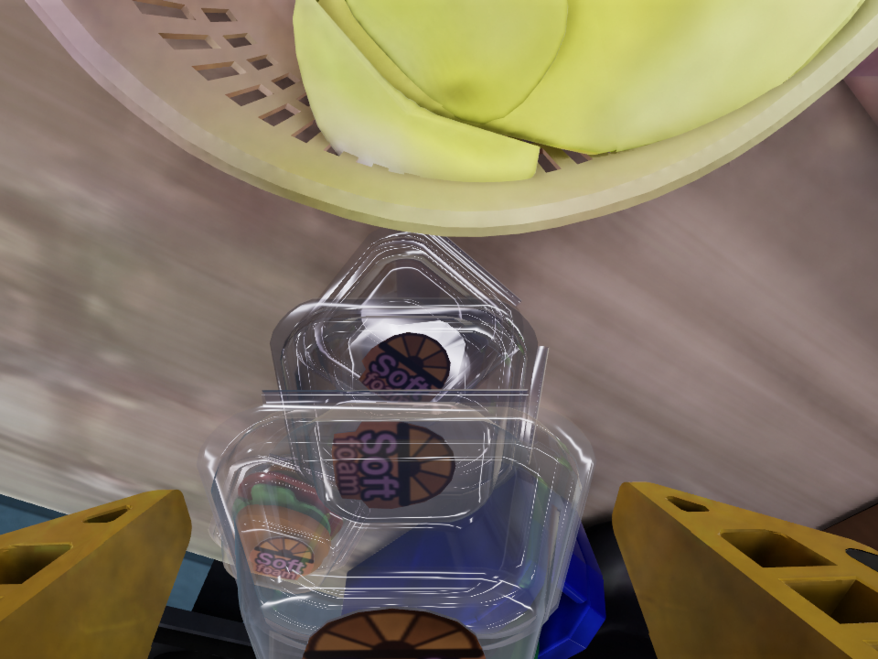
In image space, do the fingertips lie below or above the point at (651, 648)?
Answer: above
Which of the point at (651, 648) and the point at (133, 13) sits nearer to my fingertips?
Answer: the point at (133, 13)
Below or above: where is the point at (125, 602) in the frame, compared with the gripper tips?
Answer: below
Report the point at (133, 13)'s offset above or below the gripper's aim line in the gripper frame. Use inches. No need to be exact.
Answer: 4 in up
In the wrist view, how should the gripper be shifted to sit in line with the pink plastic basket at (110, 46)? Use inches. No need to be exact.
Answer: 2 in left and 4 in up
